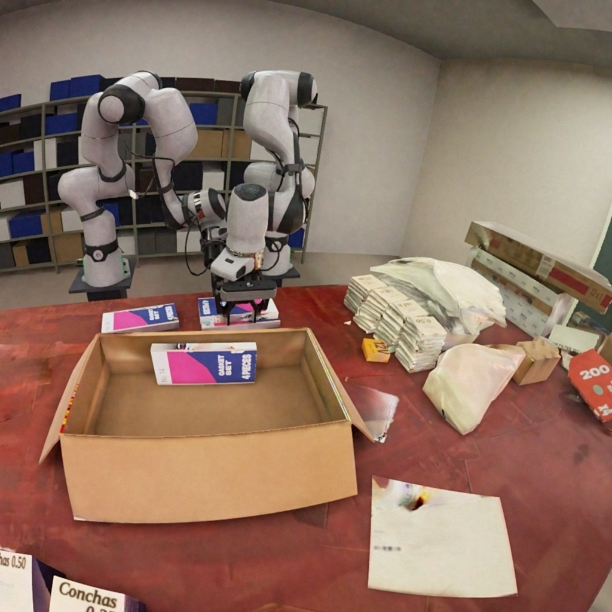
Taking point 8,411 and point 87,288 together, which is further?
point 87,288

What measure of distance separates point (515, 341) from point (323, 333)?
735 millimetres

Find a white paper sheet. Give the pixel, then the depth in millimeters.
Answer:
(428,541), 390 millimeters

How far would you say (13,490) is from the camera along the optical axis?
0.309 m

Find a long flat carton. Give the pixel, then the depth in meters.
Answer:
(587, 292), 0.889 meters

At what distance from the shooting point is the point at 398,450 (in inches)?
22.00

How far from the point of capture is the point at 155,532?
351mm

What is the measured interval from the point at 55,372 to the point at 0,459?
26.1 centimetres

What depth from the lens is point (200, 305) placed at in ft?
2.720

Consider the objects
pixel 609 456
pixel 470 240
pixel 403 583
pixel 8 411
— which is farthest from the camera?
pixel 470 240

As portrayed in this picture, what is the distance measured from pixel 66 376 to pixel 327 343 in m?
0.667

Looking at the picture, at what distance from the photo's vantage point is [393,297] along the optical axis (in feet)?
2.982

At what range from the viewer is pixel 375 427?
1.997ft

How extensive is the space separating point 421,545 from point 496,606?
0.615 ft

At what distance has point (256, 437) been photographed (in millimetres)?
426

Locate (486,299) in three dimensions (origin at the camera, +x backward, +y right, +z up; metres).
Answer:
(-0.910, 0.585, 0.022)

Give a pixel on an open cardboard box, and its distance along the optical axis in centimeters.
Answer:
[186, 472], 38.4 centimeters

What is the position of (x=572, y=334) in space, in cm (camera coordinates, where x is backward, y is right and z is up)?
(-89.3, 100.8, -10.8)

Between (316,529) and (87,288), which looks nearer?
(316,529)

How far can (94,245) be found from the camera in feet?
2.729

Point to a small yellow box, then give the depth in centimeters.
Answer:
(372, 346), 80.3 centimeters
